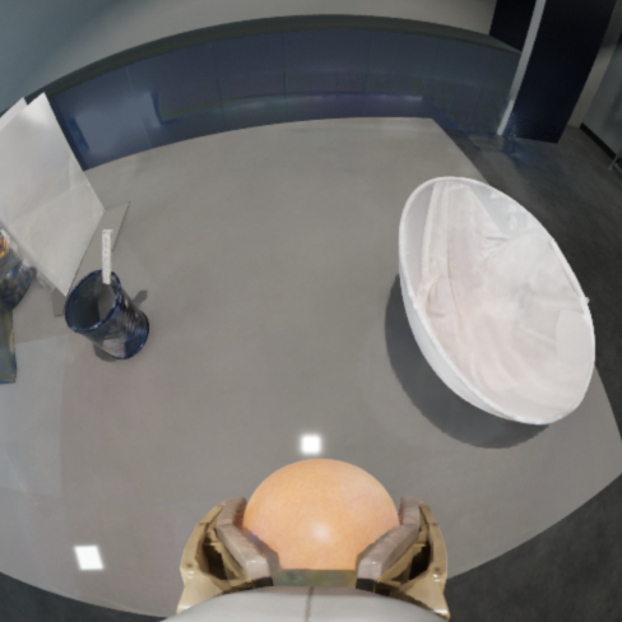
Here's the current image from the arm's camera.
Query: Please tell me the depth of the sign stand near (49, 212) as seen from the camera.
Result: 39.6 centimeters
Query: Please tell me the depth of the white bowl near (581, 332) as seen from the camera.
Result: 32.3 centimeters
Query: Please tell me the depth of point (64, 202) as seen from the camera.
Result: 43.1 centimeters
